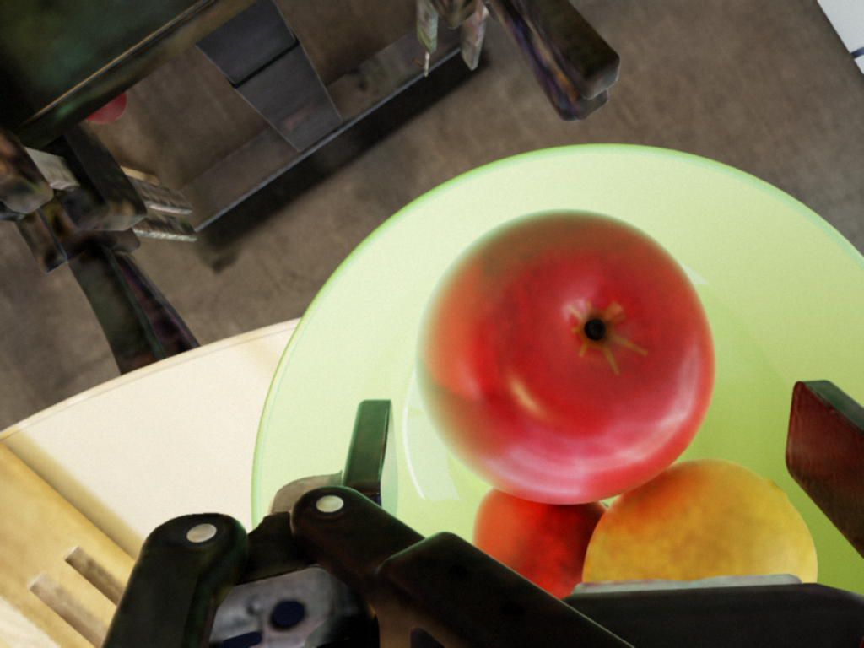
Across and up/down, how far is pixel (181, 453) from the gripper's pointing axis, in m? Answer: 0.117 to the left, 0.047 down
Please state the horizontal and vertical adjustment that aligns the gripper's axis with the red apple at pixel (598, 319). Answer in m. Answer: 0.004 to the right, 0.020 up
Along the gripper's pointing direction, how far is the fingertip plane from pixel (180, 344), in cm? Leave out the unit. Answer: 18.1
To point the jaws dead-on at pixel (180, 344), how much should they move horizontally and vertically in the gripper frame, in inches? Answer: 6.1 to the left, 2.1 down
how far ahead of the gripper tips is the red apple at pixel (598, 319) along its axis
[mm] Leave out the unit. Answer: 6
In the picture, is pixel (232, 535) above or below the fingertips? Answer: below
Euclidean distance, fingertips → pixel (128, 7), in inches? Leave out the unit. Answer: 8.7
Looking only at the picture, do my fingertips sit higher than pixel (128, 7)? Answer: no
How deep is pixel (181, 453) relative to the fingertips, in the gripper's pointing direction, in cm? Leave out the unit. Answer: 6.4
